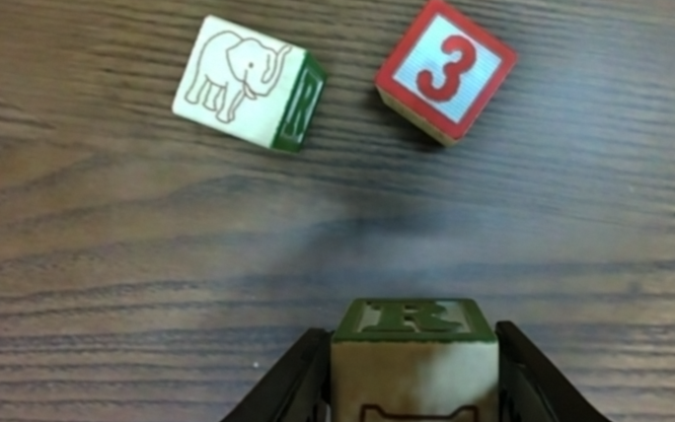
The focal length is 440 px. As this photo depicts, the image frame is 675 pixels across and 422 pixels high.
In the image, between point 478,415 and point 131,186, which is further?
point 131,186

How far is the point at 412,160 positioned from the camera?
0.148 meters

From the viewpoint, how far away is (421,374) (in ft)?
0.247

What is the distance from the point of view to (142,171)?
16.7cm

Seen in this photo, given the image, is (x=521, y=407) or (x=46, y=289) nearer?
(x=521, y=407)

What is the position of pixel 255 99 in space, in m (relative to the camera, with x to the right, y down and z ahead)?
(-0.021, -0.032, 0.126)

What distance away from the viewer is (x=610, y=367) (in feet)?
0.460

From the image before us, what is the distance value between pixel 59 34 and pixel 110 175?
5.3 cm

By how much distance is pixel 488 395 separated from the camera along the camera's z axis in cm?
7.3

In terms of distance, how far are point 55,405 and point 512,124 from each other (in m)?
0.187

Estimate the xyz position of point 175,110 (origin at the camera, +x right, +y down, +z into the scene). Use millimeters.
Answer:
(-43, -29, 131)

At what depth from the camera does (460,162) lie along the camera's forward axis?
0.145 metres

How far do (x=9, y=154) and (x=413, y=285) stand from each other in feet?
0.489

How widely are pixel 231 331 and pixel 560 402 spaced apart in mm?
125

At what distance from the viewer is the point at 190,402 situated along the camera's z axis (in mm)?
170

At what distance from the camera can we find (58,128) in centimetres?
17.2
